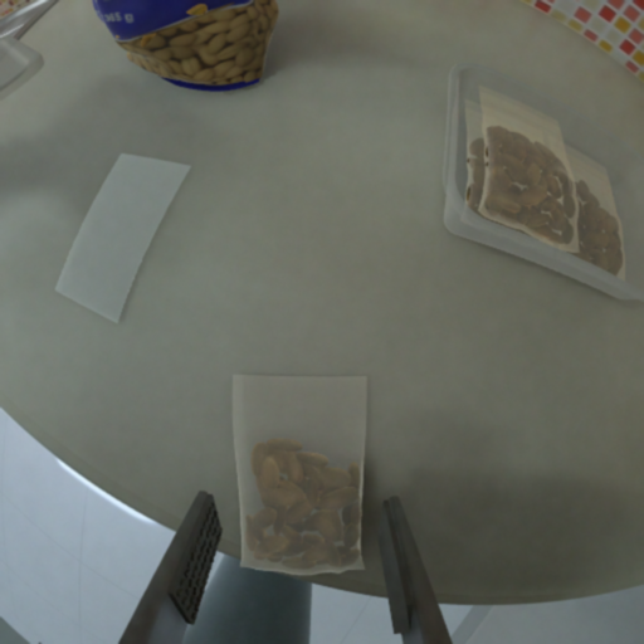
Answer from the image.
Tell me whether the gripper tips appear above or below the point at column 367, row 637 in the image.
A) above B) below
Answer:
A
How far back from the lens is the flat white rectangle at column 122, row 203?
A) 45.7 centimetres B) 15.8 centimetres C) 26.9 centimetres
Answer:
B
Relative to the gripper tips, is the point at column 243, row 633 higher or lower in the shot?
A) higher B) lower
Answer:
B
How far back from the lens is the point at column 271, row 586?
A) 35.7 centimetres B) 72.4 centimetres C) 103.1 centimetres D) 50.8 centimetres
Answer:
A
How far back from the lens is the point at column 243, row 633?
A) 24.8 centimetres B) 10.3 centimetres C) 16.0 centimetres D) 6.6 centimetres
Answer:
A
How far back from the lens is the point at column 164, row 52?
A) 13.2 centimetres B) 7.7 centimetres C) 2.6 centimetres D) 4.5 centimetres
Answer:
A
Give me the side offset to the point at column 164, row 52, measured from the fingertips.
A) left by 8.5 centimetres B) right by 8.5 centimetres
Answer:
A
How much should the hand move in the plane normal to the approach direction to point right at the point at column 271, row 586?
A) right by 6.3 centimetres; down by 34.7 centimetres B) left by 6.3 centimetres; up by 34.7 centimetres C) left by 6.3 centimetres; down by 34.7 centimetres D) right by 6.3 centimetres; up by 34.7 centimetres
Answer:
C
